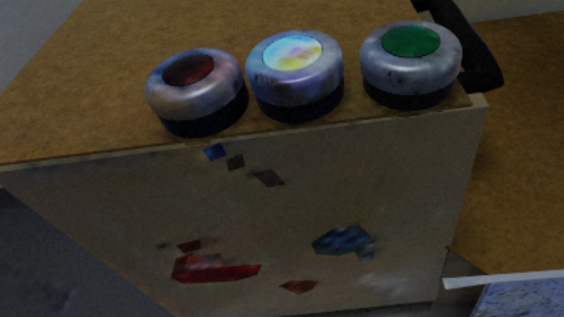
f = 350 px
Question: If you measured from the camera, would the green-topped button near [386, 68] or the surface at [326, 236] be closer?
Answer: The green-topped button near [386, 68].

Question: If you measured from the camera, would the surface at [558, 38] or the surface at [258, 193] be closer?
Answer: The surface at [258, 193].

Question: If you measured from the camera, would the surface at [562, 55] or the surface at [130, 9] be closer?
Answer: The surface at [130, 9].

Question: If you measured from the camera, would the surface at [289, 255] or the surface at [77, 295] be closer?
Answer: The surface at [289, 255].

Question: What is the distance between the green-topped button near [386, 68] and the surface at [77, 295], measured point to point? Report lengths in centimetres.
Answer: 178.9 centimetres.

